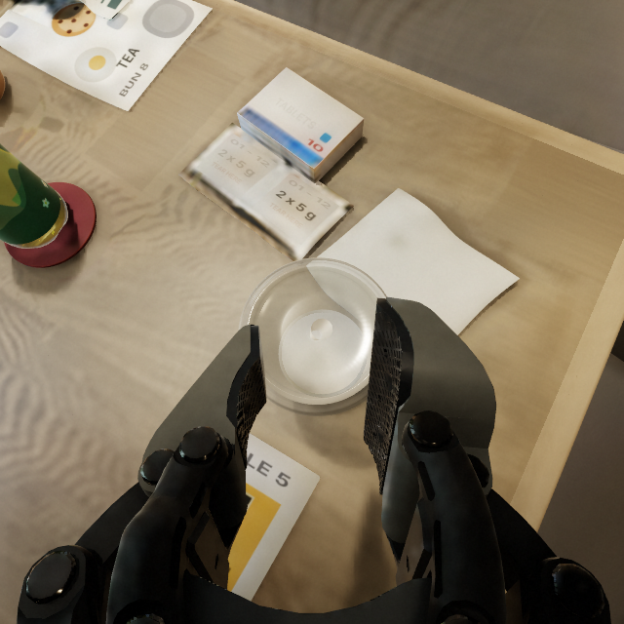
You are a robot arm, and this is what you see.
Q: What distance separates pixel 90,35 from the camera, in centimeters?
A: roughly 44.8 centimeters
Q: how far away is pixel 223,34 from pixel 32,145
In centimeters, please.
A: roughly 23.3 centimeters
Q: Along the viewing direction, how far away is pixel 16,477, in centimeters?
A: roughly 32.2 centimeters
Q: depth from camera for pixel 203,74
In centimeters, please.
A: roughly 42.5 centimeters
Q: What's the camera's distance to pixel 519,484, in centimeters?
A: roughly 29.8 centimeters
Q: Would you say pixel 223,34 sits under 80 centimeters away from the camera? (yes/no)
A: yes
